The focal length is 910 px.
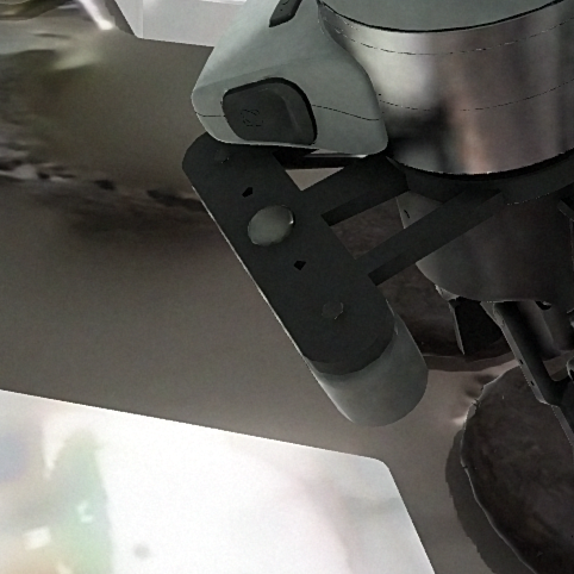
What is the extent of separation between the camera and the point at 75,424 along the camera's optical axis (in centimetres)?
50.4

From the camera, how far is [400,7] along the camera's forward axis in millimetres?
216

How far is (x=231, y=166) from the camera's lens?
300mm

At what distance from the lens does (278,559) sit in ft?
1.459

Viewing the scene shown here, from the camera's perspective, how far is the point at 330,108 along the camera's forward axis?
0.258 meters

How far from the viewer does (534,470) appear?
48.2cm

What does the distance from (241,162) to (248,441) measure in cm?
24.1

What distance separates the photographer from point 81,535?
0.448 metres

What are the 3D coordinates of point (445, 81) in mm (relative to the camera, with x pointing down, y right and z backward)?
(-51, 40, -226)

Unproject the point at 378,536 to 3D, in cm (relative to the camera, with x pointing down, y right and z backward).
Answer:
(12.8, 4.7, -46.0)

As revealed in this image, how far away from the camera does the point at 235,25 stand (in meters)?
0.293

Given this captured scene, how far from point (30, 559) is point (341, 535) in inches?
5.78

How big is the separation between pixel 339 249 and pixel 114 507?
0.257 metres

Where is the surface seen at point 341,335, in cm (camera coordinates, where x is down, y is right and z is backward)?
(1.3, 1.4, -23.9)

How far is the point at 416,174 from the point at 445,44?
5.5 centimetres

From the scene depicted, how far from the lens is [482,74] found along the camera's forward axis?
0.222m
